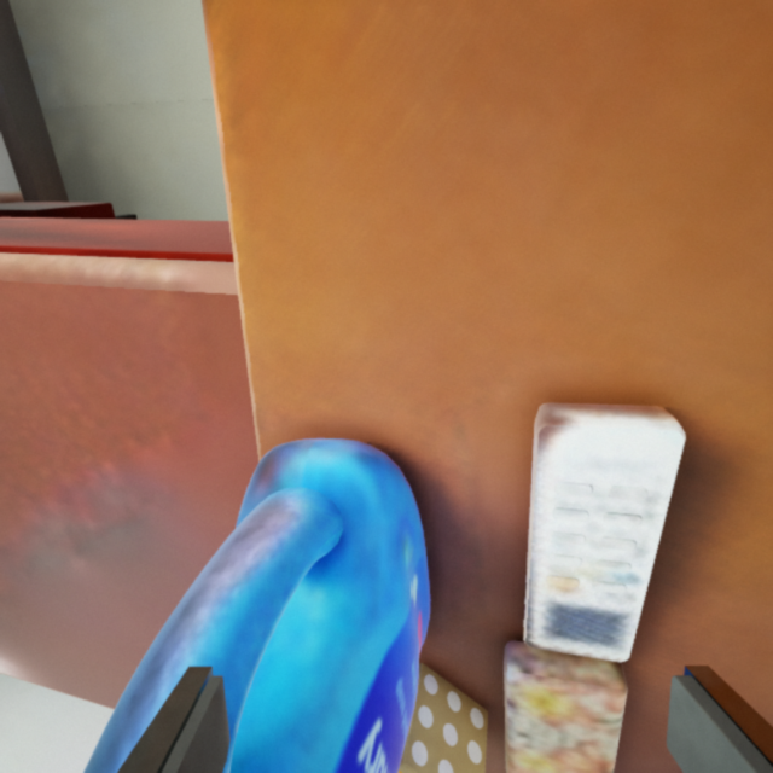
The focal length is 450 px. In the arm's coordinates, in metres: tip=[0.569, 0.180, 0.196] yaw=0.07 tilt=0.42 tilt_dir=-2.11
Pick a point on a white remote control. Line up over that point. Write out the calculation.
White remote control: pixel (582, 568)
Going straight down, the gripper lands at: (487, 396)
Offset right in the image ≈ 0.046 m
Offset up in the image ≈ -0.064 m
Image right, in the arm's axes = (cos(yaw), sin(yaw)) = (cos(0.07), sin(0.07)) = (0.998, 0.070)
Image up, in the arm's axes = (-sin(yaw), cos(yaw)) = (-0.070, 0.998)
Move = offset right × image right + offset up × image up = 0.046 × (0.998, 0.070) + (-0.064) × (-0.070, 0.998) = (0.050, -0.061) m
Target = tip + move = (0.569, 0.180) + (0.050, -0.061) = (0.619, 0.119) m
Length of the move = √(0.050² + (-0.061)²) = 0.079 m
Lined up before moving (within 0.02 m)? 0.079 ≥ 0.02, so no
